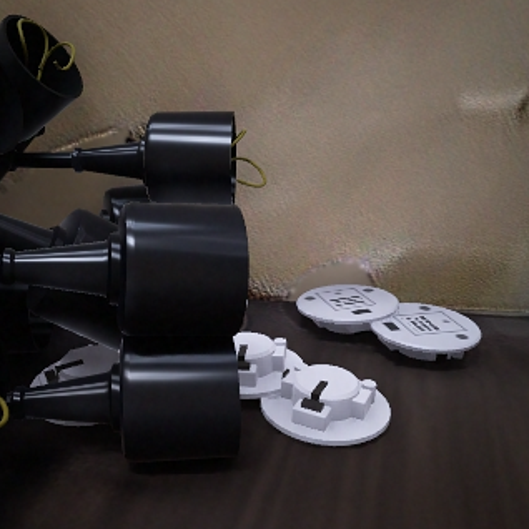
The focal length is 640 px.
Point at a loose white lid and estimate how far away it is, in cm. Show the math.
Pixel: (343, 415)
Edge pixels: (281, 390), (387, 426)
Size in pixels = sqrt((387 - 281)**2 + (426 - 390)**2) = 112 px
Actual size ~ 3.2 cm
Distance = focal length * actual size / size in pixels = 640 * 3.2 / 112 = 18.3 cm
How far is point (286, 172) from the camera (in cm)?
24.7
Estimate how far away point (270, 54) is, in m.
0.229
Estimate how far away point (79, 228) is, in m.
0.171
